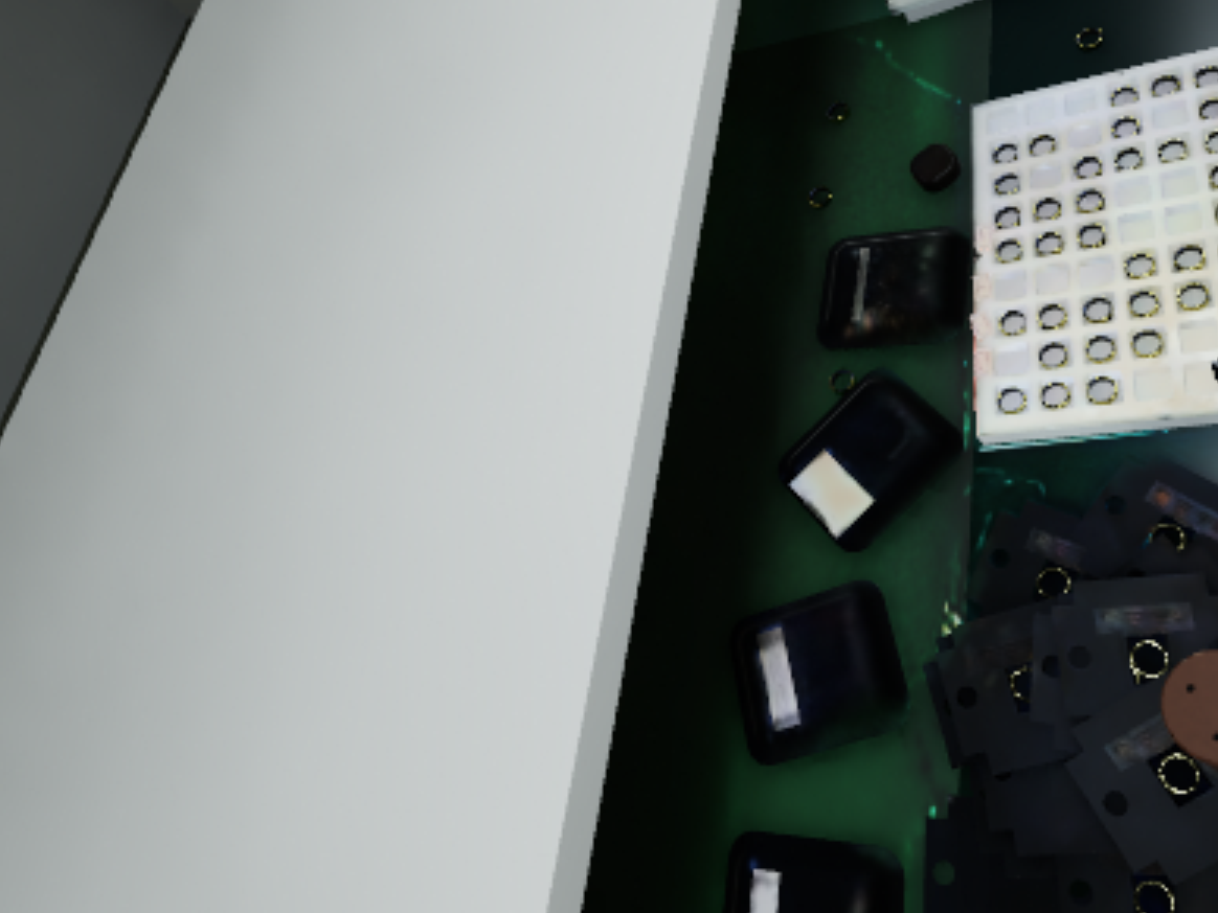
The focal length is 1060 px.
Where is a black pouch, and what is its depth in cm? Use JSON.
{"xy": [905, 440], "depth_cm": 87.3}
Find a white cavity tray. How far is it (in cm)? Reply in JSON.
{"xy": [1068, 277], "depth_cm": 88.0}
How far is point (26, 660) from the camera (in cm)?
53.5
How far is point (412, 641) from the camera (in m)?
0.422
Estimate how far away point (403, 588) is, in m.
0.437
